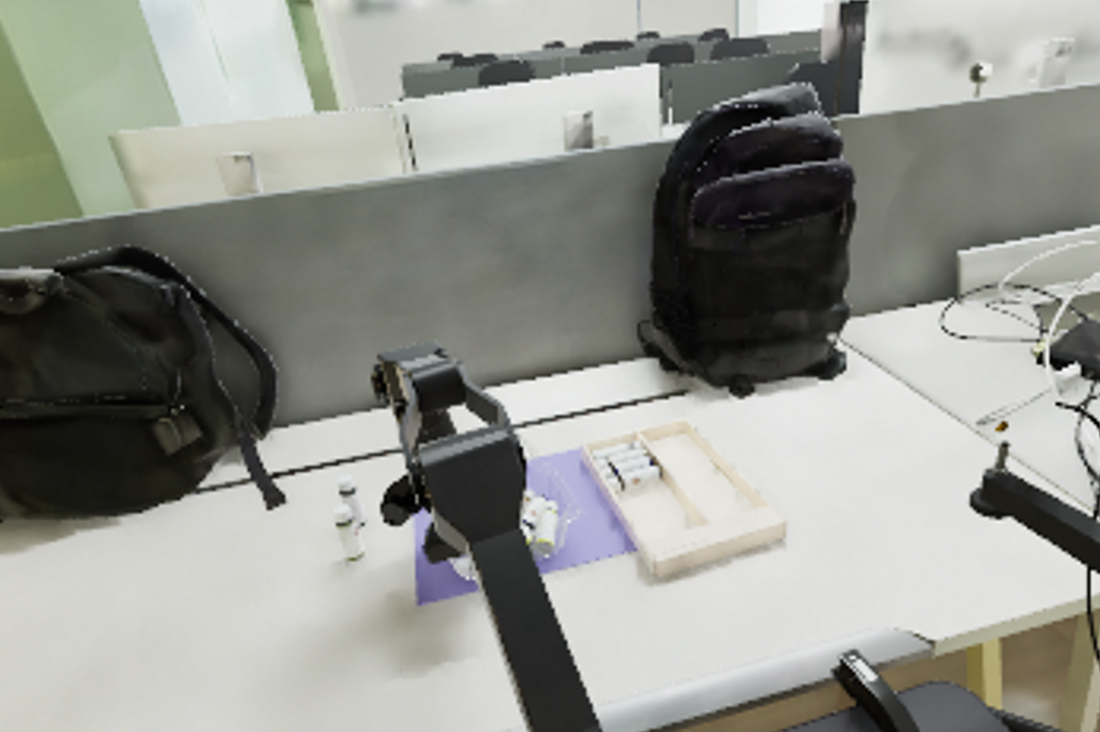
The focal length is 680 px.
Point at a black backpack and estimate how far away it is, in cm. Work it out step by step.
Position in the image: (68, 372)
Endpoints: (1, 270), (77, 519)
Apparent size = sqrt((77 - 1)^2 + (519 - 270)^2) = 260 px
Actual size ≈ 36.6 cm
Depth = focal length * actual size / apparent size = 680 * 36.6 / 260 = 95.7 cm
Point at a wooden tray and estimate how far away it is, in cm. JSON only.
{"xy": [711, 505], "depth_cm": 92.7}
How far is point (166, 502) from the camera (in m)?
1.050
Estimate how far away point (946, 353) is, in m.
1.260
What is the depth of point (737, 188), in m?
1.072
